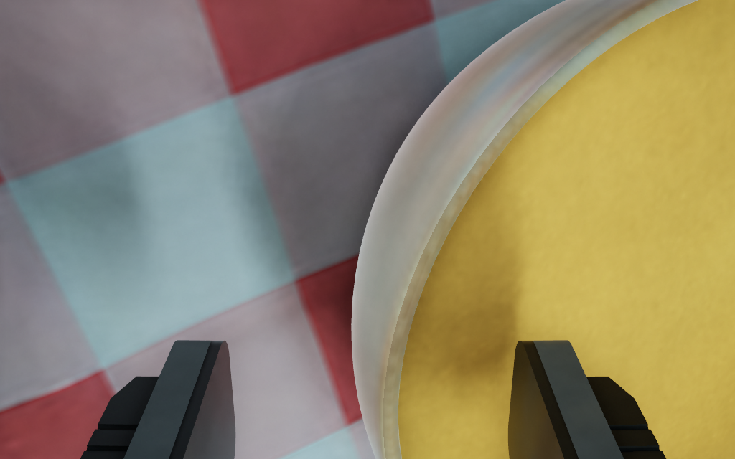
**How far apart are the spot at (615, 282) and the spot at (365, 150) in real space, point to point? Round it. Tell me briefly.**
Close to 5 centimeters.

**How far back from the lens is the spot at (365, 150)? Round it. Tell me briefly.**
About 15 centimeters.

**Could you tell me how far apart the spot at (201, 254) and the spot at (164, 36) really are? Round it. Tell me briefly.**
Somewhere around 4 centimeters.

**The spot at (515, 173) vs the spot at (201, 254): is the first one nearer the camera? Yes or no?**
Yes.

